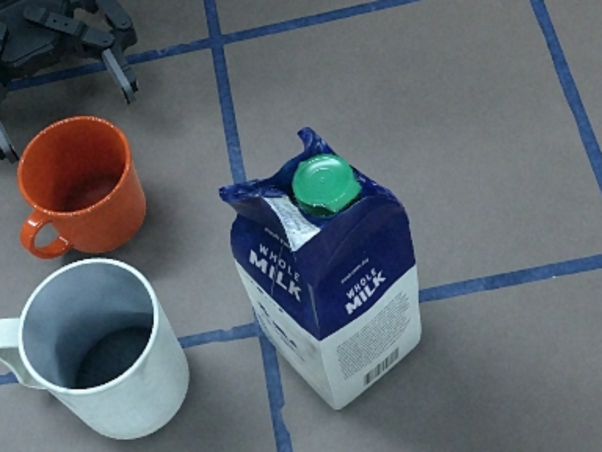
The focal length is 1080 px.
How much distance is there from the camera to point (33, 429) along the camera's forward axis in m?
0.69

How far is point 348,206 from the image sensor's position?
1.730ft

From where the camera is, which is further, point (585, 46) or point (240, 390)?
point (585, 46)

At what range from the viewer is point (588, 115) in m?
0.75

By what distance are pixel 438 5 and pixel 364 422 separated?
325 mm

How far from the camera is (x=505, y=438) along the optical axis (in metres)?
0.65

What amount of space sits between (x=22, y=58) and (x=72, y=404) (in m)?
0.27

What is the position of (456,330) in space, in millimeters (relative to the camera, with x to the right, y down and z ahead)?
(98, 65, 686)

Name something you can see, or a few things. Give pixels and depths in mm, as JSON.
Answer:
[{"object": "white cup", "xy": [110, 309], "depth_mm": 682}, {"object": "orange cup", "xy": [108, 198], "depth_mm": 686}]

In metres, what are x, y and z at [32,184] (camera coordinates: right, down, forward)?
(-0.180, -0.028, 0.716)

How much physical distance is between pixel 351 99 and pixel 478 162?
10.4 cm

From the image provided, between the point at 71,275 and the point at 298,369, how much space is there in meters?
0.15

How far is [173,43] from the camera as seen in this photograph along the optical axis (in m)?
0.82

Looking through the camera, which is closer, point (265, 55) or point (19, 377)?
point (19, 377)

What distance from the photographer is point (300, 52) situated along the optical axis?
80.4 centimetres

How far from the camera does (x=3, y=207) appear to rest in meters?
0.77

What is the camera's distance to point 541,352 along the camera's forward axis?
2.204 ft

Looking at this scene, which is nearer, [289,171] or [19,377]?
[289,171]
